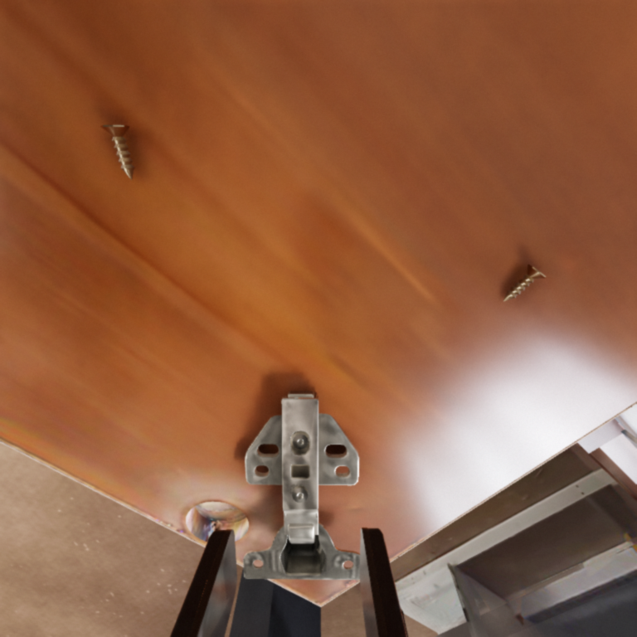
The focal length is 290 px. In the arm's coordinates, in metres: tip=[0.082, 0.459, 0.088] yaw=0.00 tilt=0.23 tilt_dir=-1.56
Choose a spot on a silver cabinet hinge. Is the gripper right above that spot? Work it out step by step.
Silver cabinet hinge: at (296, 541)
Where the gripper would land: (304, 444)
Offset right in the image ≈ -0.004 m
Offset up in the image ≈ -0.051 m
Image right, in the arm's axes = (cos(yaw), sin(yaw)) = (cos(0.00), sin(0.00)) = (1.000, 0.000)
Image up, in the arm's axes = (-sin(yaw), cos(yaw)) = (0.000, 1.000)
Move = offset right · image right + offset up · image up = -0.004 · (1.000, 0.000) + (-0.051) · (0.000, 1.000) = (-0.004, -0.051) m
Goal = tip + move = (0.082, 0.459) + (-0.004, -0.051) = (0.078, 0.408) m
Length of the move = √((-0.004)² + (-0.051)²) = 0.051 m
Lined up (within 0.02 m)? 0.051 ≥ 0.02, so no
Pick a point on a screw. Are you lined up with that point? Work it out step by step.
Screw: at (531, 276)
Where the gripper would land: (304, 444)
Offset right in the image ≈ 0.088 m
Offset up in the image ≈ 0.074 m
Image right, in the arm's axes = (cos(yaw), sin(yaw)) = (cos(0.00), sin(0.00)) = (1.000, 0.000)
Image up, in the arm's axes = (-sin(yaw), cos(yaw)) = (0.000, 1.000)
Move = offset right · image right + offset up · image up = 0.088 · (1.000, 0.000) + 0.074 · (0.000, 1.000) = (0.088, 0.074) m
Goal = tip + move = (0.082, 0.459) + (0.088, 0.074) = (0.170, 0.533) m
Length of the move = √(0.088² + 0.074²) = 0.115 m
Lined up (within 0.02 m)? 0.115 ≥ 0.02, so no
